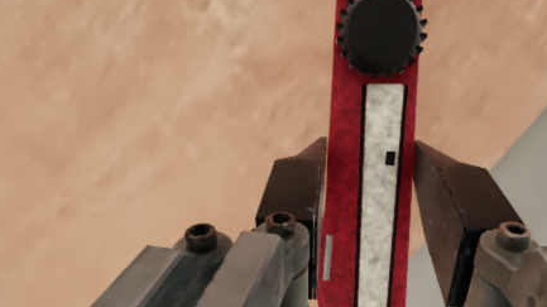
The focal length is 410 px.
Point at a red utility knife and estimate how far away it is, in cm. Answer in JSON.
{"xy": [392, 6], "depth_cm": 11.3}
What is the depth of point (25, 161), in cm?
20.6
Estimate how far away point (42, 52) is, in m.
0.20
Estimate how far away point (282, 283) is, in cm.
6.4
